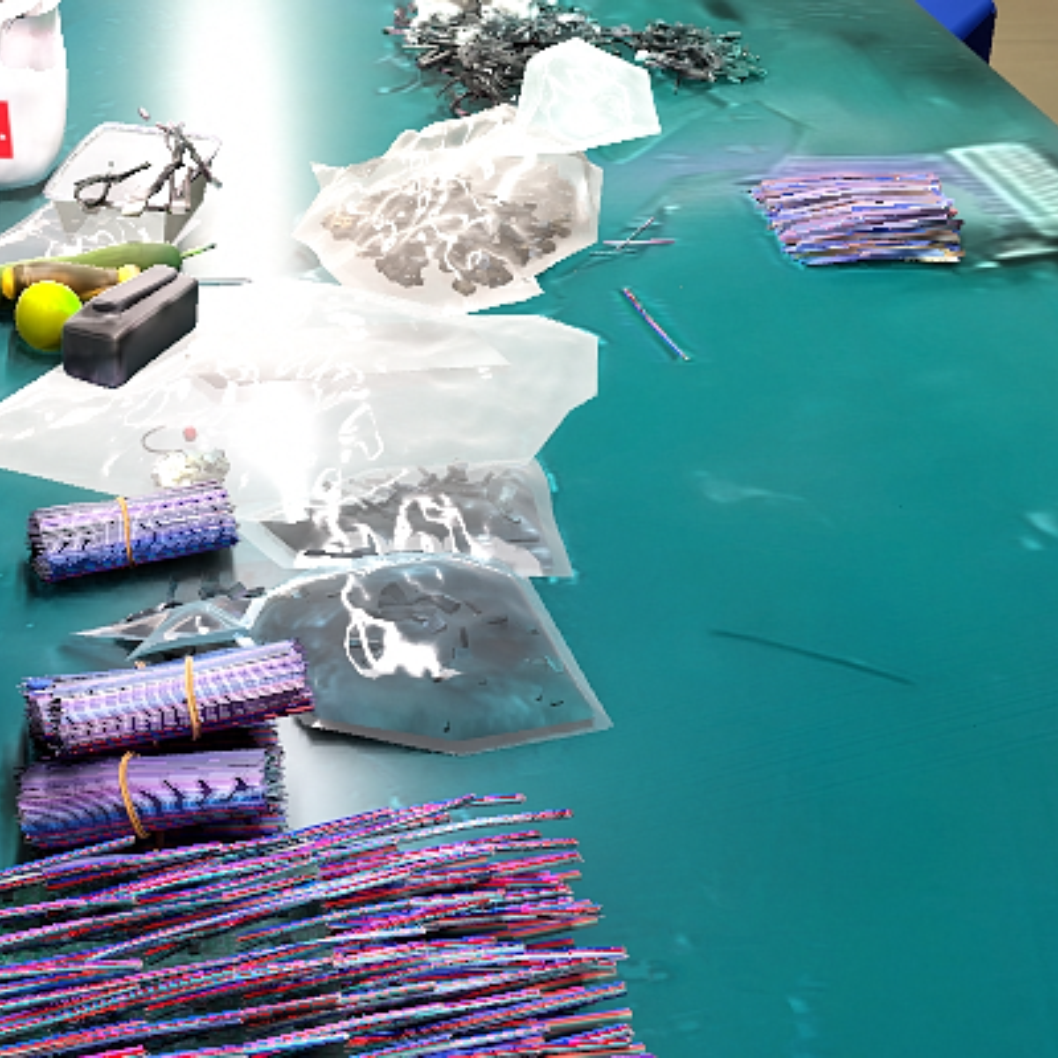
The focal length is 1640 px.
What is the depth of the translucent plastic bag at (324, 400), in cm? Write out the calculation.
Real size: about 34.7 cm
Edge pixels: (2, 400), (587, 400)
Size in the image = 587 - 2 = 585 px
Depth = focal length * real size / size in the image = 1640 * 34.7 / 585 = 97.3 cm
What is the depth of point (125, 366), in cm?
97.9
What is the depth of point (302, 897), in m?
0.572
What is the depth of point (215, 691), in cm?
64.1
